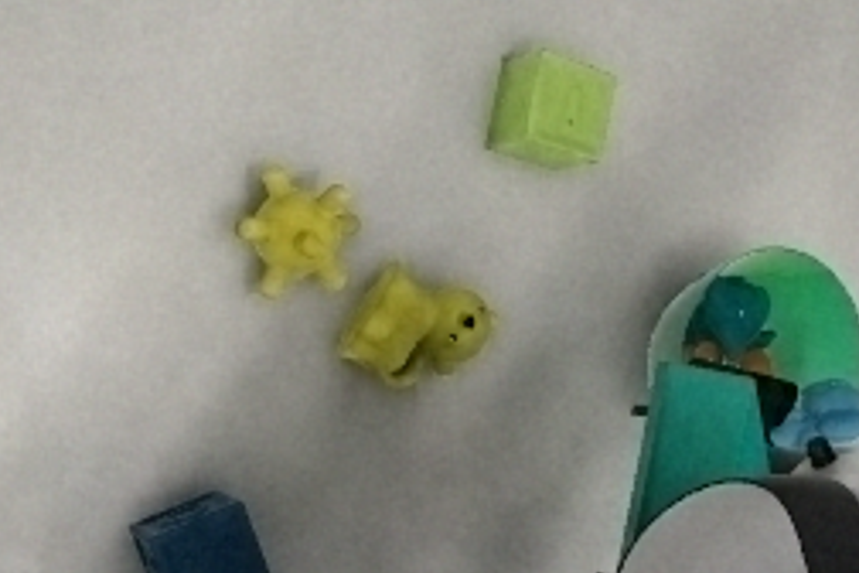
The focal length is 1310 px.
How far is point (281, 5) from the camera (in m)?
0.752
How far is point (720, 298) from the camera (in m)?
0.822
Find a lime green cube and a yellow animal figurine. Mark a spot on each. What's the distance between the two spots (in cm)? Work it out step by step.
Lime green cube: at (570, 104), depth ~ 78.0 cm
Yellow animal figurine: at (455, 315), depth ~ 77.1 cm
Offset in the image plane ~ 14.4 cm
Depth offset = 78.0 - 77.1 = 0.9 cm
Total distance = sqrt(offset in the image plane**2 + depth offset**2) = sqrt(14.4**2 + 0.9**2) = 14.4 cm
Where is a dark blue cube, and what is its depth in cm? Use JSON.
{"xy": [196, 550], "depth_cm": 69.5}
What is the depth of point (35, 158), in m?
0.697
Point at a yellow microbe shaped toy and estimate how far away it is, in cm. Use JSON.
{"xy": [298, 250], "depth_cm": 70.8}
